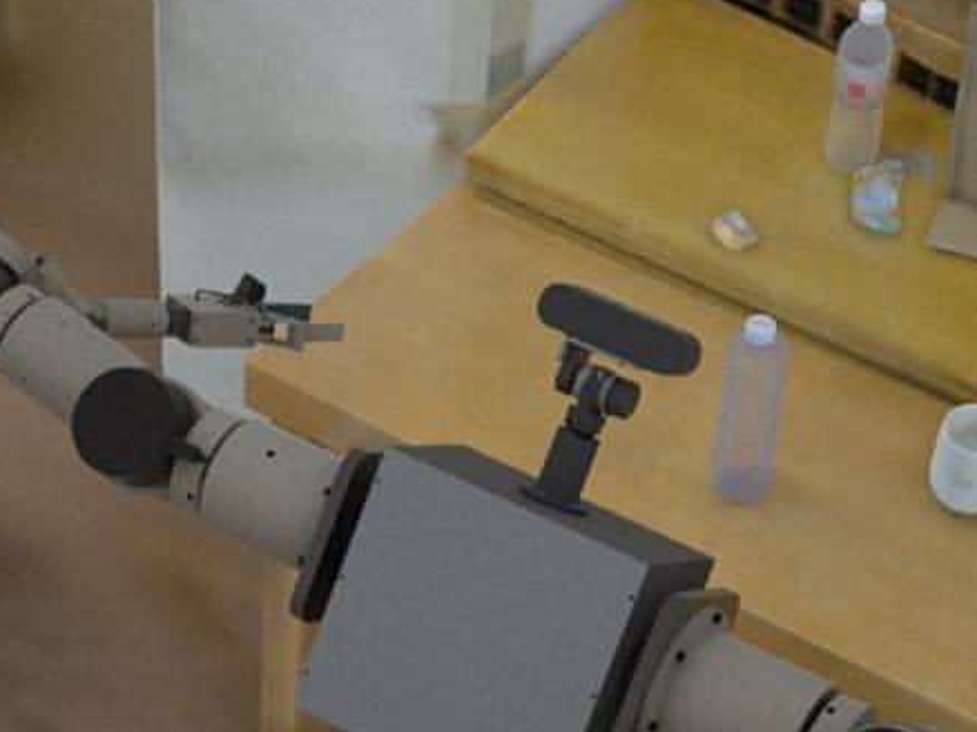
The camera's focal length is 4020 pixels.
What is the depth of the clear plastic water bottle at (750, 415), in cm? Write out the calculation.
Real size ≈ 6.7 cm
Endpoints: (718, 411), (778, 420)
Size in pixels = √((778 − 718)² + (420 − 411)²) = 61 px
Depth = focal length × real size ÷ size in pixels = 4020 × 6.7 ÷ 61 = 441.5 cm
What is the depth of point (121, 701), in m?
5.304
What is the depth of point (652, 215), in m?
4.851
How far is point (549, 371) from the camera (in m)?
4.703
